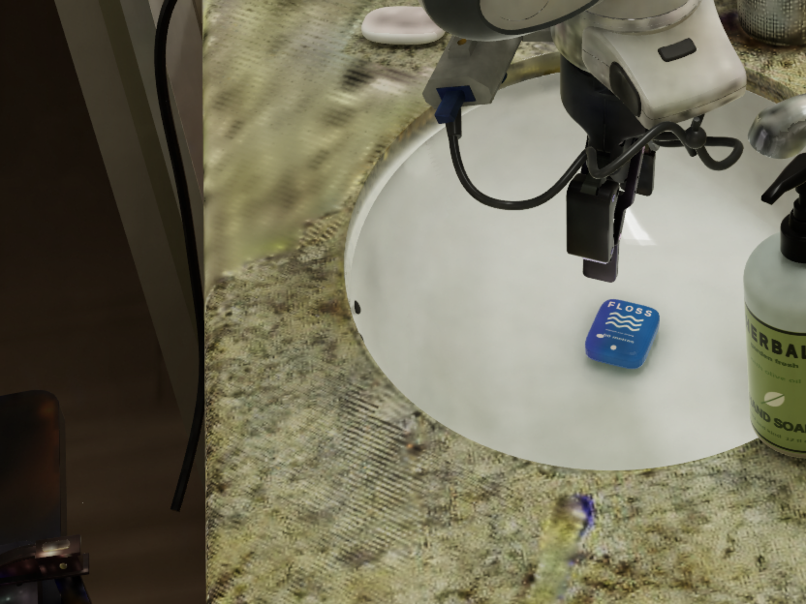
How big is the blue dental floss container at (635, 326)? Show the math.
Actual span ≈ 4.5 cm
Edge pixels: (592, 323), (652, 344)
Span in the image = sqrt((652 - 592)^2 + (344 - 323)^2) = 64 px
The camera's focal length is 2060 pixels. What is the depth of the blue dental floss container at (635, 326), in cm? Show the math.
Depth = focal length * actual span / span in the image = 2060 * 4.5 / 64 = 144.8 cm
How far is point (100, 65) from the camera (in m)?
1.797
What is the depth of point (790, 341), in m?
1.100
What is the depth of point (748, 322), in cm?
112.2
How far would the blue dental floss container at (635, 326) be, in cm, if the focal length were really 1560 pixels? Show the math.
Depth = focal length * actual span / span in the image = 1560 * 4.5 / 64 = 109.7 cm
